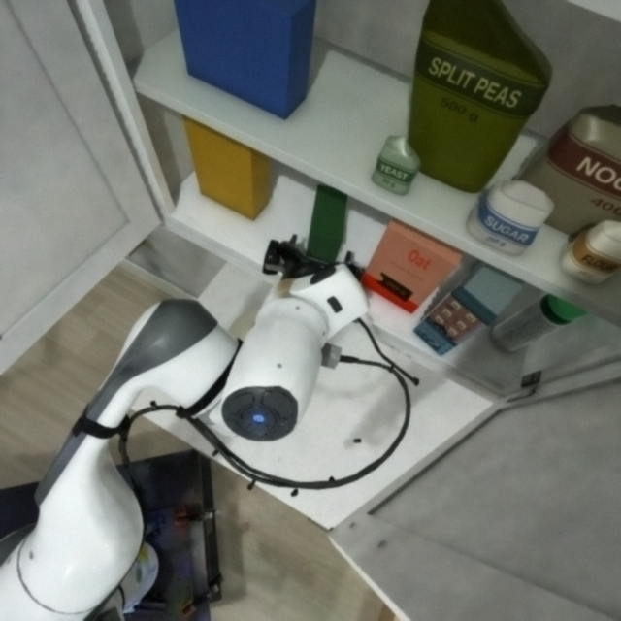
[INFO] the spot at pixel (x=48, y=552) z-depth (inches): 13.2
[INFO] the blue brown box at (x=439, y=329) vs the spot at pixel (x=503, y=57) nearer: spot at pixel (x=503, y=57)
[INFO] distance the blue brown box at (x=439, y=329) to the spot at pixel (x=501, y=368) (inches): 6.4
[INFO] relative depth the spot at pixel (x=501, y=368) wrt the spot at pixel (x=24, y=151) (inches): 8.6
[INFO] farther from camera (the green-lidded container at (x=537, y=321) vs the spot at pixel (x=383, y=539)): green-lidded container at (x=537, y=321)
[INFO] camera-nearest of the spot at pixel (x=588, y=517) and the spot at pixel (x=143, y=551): spot at pixel (x=588, y=517)
